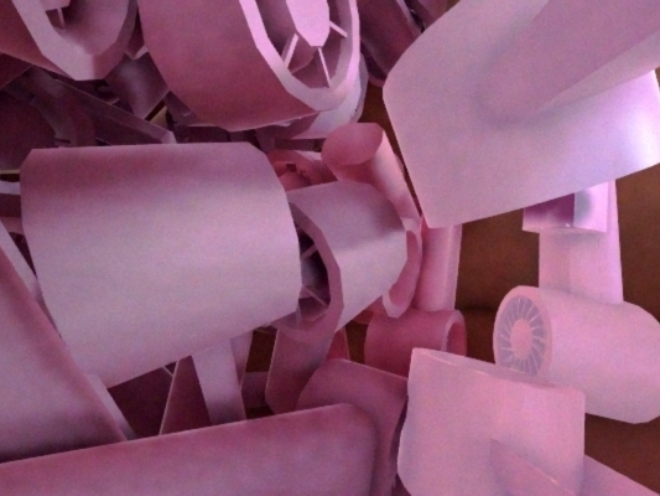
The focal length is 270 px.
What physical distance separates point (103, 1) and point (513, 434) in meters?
0.188

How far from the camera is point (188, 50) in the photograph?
8.1cm

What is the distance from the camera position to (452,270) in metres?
0.184

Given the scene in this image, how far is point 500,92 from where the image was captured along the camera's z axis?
0.181ft

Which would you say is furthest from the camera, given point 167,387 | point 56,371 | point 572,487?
point 167,387

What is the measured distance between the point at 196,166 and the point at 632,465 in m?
0.218

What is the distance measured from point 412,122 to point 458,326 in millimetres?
154

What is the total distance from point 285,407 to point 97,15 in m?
0.205

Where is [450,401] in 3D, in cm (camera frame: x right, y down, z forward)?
(4.2, 5.3, 9.4)

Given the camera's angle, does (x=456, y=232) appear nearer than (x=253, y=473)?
No

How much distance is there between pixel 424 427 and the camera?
0.099 metres

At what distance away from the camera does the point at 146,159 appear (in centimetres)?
6.0

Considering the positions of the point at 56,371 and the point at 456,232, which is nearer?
the point at 56,371

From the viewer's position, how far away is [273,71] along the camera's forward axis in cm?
7.5

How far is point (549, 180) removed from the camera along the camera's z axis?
5.9 centimetres

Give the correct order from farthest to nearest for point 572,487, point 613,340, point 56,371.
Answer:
point 613,340 → point 572,487 → point 56,371

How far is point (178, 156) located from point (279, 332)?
0.379 feet

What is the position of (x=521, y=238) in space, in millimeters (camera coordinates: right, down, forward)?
(167, -8, 237)

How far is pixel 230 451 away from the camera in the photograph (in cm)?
6.1

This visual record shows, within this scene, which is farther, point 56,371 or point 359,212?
point 359,212

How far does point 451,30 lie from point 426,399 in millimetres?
114

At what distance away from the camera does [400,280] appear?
18.5cm

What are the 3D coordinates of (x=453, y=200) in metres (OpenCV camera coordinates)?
(0.034, -0.013, 0.074)
